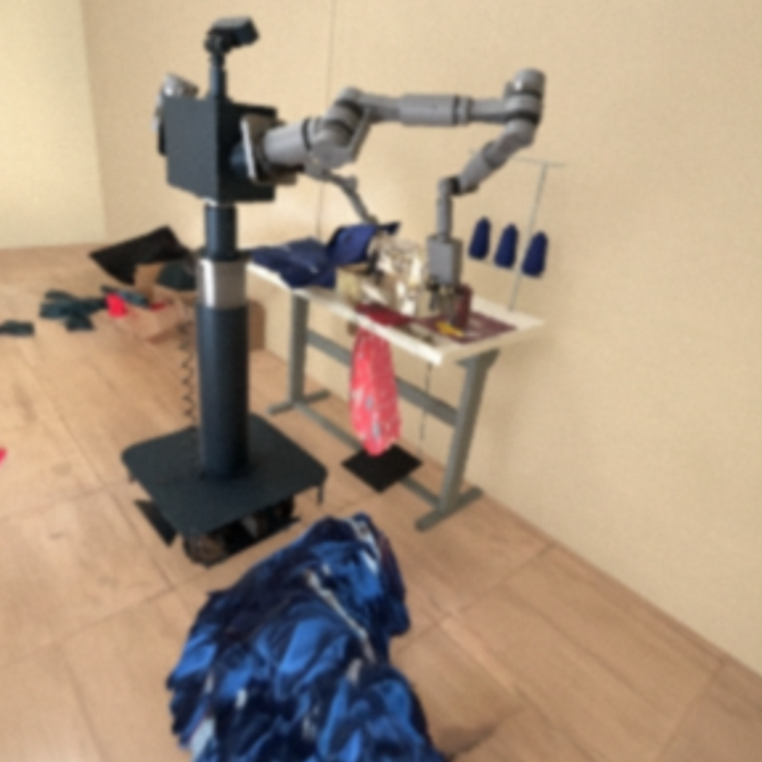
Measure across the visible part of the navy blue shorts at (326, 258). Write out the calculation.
Real size ≈ 42.4 cm
Edges: (283, 282), (394, 222)
Apparent size = √((394 - 283)² + (282 - 222)²) = 126 px
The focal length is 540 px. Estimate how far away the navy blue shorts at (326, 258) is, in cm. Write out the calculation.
Depth = focal length · real size / apparent size = 540 · 42.4 / 126 = 181.7 cm
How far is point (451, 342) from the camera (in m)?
1.525
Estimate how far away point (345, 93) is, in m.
1.114
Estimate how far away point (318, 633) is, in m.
1.349
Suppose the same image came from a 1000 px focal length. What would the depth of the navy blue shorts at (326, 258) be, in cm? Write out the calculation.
Depth = focal length · real size / apparent size = 1000 · 42.4 / 126 = 336.5 cm
